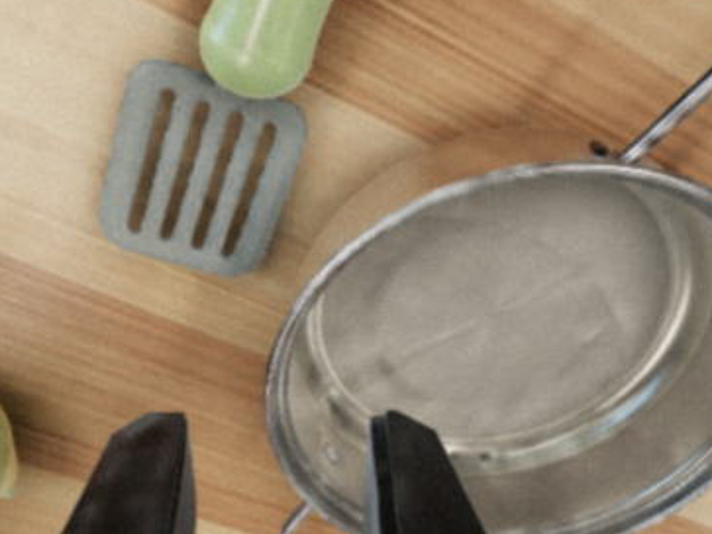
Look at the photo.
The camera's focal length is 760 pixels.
Q: Please verify whether the lens is less than 22 cm from the silver metal pot @ 671,356. Reply YES or NO.
A: YES
Q: does the spot at 314,428 exceed 7 cm in distance from the camera
Reply YES or NO.
A: YES
Q: Please identify which of the spot at 385,503 and the spot at 81,46 is nearest the camera. Use a full sentence.
A: Of the spot at 385,503 and the spot at 81,46, the shallower in depth is the spot at 385,503.
Q: what's the real distance the silver metal pot @ 671,356 to the spot at 328,474
Answer in centimeters. Use a full sentence.
A: The 3D distance between the silver metal pot @ 671,356 and the spot at 328,474 comes to 8.1 cm.
Q: Between the spot at 314,428 and the spot at 385,503, how far is it (centimeters)? Use a full sentence.
A: The real-world distance between the spot at 385,503 and the spot at 314,428 is approximately 5.9 cm.
Q: How far is the spot at 157,326 from the spot at 81,46 (centimeters)? Use a full sentence.
A: Going straight from the spot at 157,326 to the spot at 81,46 covers 6.1 cm.
Q: Length of the straight line joining the spot at 442,161 and the spot at 483,195 (centimeters)? Use a full sentence.
A: The spot at 442,161 and the spot at 483,195 are 2.0 cm apart.
Q: What distance is the spot at 483,195 from the camera at (centimeters)? Use a full sentence.
A: Relative to the camera, the spot at 483,195 sits at a depth of 15.2 cm.
